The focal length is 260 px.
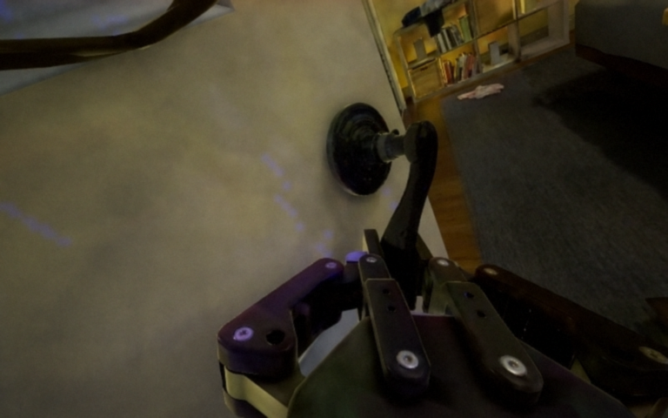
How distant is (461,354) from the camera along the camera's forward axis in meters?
0.075

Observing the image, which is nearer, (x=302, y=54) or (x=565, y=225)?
(x=302, y=54)

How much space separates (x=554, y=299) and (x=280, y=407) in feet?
0.328

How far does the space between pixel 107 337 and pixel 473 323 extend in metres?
0.132

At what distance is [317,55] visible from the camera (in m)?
0.161

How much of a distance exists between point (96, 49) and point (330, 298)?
0.113m

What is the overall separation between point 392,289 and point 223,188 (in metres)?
0.091

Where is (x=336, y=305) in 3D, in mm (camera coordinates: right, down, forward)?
(1, 42, 115)

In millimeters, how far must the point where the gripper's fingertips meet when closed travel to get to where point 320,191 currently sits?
56

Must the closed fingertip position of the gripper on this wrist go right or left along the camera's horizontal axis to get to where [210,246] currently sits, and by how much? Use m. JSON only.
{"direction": "left", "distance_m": 0.094}

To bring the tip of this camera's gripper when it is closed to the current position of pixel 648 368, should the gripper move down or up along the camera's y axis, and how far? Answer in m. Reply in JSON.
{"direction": "down", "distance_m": 0.018}

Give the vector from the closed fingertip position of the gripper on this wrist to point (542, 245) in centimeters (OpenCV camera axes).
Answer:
(79.0, 12.0, 87.9)

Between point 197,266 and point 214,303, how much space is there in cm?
2.1

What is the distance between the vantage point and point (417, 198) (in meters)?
0.150

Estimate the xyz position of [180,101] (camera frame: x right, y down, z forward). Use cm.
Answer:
(-6.6, -4.6, 11.3)

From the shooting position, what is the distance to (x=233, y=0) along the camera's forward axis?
12.5cm

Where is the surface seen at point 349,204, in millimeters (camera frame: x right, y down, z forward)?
(11, -3, 189)

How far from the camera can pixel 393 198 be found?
0.226 m

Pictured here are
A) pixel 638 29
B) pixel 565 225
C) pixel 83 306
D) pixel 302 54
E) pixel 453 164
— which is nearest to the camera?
pixel 83 306

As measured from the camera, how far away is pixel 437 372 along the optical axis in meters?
0.070

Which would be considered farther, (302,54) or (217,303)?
(302,54)

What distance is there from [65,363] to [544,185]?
1.628 m

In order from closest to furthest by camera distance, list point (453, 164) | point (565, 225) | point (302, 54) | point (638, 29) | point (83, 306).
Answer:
point (83, 306), point (302, 54), point (565, 225), point (638, 29), point (453, 164)

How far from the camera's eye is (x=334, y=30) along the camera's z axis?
0.169 meters

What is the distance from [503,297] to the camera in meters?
0.117

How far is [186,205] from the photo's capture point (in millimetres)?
117

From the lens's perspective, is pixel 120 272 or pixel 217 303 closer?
pixel 120 272
